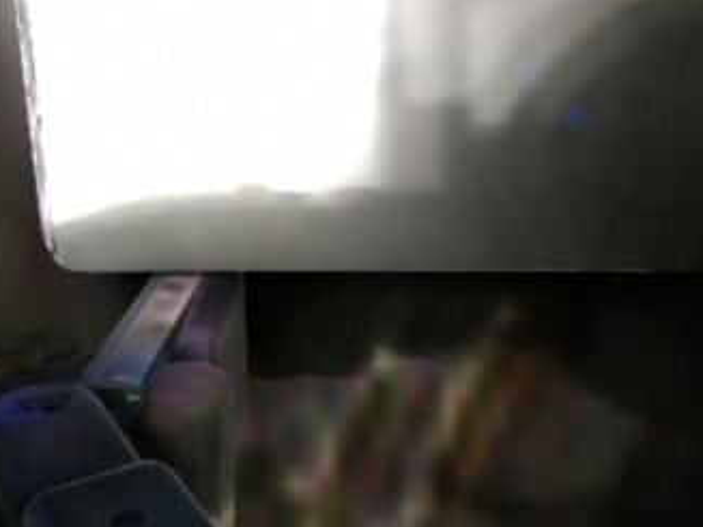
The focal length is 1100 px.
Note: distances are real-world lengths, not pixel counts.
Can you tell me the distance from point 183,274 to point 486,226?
41 mm

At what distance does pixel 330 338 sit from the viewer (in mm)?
171

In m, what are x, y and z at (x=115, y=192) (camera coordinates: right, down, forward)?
(-0.030, -0.009, 0.145)

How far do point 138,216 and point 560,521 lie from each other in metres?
0.09

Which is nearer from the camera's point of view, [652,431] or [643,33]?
[643,33]

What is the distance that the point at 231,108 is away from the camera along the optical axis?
0.14 metres

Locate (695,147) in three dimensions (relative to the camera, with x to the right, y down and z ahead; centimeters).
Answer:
(4.4, -1.5, 13.5)

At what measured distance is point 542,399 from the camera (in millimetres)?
171

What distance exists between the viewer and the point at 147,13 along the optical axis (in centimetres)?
13.6

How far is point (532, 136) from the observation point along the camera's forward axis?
0.14 meters

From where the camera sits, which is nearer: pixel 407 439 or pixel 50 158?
pixel 50 158

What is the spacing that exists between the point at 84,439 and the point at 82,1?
0.186ft

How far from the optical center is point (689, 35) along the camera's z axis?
0.426 feet

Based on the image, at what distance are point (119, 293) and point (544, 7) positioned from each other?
0.261ft

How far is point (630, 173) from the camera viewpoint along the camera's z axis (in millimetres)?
137

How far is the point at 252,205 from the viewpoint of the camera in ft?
0.47

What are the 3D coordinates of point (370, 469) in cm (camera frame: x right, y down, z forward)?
(0.3, 3.3, 17.9)

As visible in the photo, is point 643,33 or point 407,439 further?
point 407,439

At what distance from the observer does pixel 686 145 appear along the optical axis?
13.5 centimetres

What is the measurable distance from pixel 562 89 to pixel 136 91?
5.3 cm

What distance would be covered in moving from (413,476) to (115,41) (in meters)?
0.08
